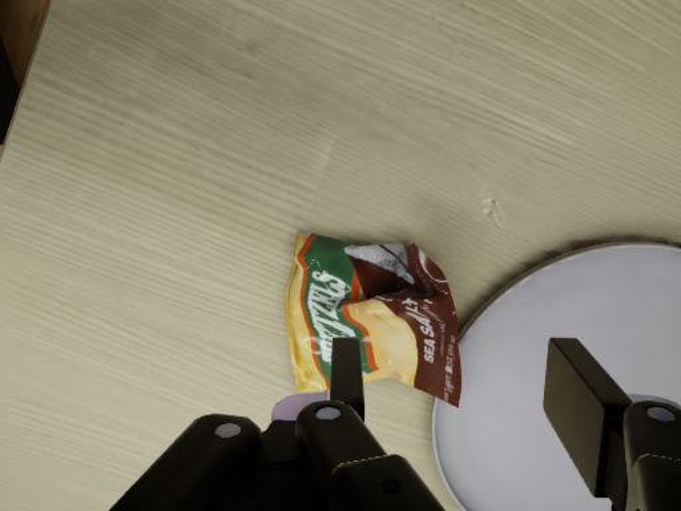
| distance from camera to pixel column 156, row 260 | 43.3 centimetres |
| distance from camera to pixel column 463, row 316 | 46.2 centimetres |
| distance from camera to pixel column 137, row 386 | 46.2 centimetres |
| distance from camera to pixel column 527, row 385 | 47.9 centimetres |
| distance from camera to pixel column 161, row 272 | 43.6 centimetres |
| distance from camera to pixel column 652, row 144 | 43.2 centimetres |
